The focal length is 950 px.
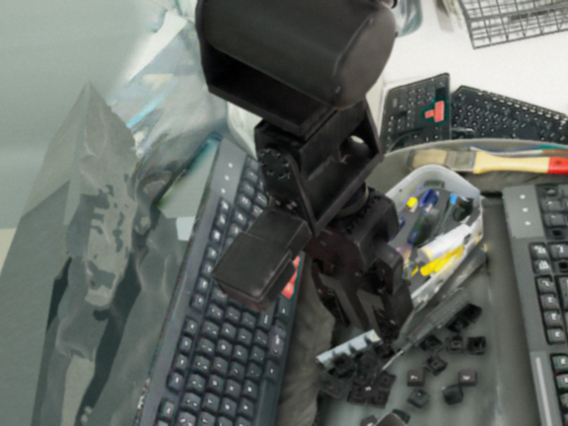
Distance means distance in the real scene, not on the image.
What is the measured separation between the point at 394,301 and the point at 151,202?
414 mm

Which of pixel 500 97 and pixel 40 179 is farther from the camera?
pixel 500 97

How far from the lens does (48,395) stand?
2.827 ft

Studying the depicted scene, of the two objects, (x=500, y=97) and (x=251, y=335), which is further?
(x=500, y=97)

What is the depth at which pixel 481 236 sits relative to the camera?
96.3cm

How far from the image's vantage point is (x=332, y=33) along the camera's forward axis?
600 mm

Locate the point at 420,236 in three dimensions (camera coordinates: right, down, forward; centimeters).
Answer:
(14.1, 2.4, 97.3)

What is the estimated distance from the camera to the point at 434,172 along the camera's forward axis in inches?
40.12

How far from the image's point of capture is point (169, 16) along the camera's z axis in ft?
3.211

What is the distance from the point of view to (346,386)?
34.34 inches

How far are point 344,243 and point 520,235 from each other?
25.5 cm

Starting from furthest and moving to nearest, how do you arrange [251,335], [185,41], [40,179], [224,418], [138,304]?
[40,179]
[138,304]
[185,41]
[251,335]
[224,418]

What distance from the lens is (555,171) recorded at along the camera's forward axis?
1.001 metres

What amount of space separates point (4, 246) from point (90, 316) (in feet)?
1.906

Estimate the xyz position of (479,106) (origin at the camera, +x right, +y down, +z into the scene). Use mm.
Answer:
(362, -198, 1747)

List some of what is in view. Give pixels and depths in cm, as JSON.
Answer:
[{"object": "paint brush", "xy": [468, 163], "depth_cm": 103.6}, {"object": "black wire basket", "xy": [552, 6], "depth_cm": 172.2}, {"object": "long screwdriver", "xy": [461, 296], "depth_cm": 89.9}]

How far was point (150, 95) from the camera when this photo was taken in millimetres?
1014

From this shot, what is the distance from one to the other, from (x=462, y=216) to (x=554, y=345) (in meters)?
0.194
